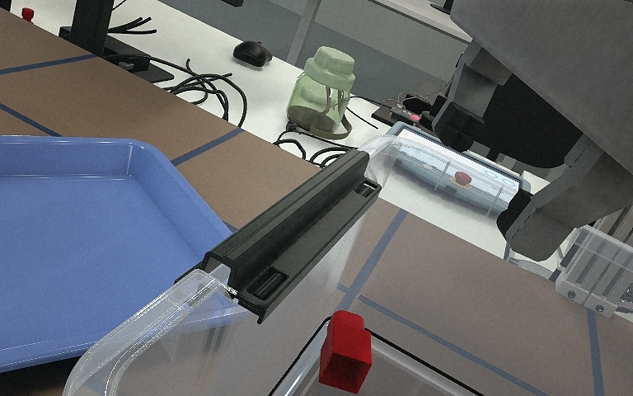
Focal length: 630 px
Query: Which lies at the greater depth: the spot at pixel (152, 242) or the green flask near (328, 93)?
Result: the green flask near (328, 93)
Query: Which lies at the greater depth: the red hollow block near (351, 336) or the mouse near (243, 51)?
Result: the mouse
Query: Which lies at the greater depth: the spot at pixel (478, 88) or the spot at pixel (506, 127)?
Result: the spot at pixel (506, 127)
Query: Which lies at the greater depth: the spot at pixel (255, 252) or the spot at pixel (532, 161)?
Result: the spot at pixel (532, 161)
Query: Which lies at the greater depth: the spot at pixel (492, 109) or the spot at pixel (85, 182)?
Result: the spot at pixel (492, 109)
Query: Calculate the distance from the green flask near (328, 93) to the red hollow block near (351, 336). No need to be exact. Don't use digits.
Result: seventy centimetres
